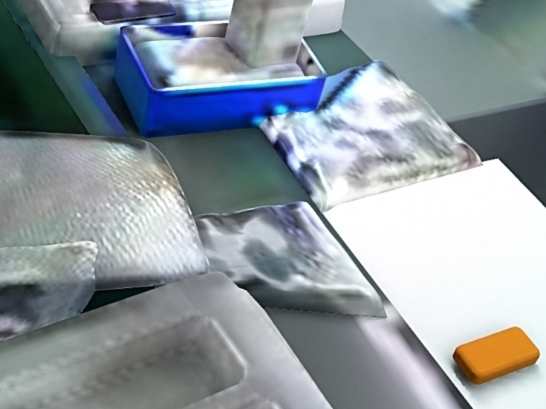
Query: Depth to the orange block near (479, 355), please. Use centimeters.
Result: 67.9
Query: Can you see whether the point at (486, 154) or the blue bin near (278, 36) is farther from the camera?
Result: point at (486, 154)
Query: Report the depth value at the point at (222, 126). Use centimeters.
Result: 80.7
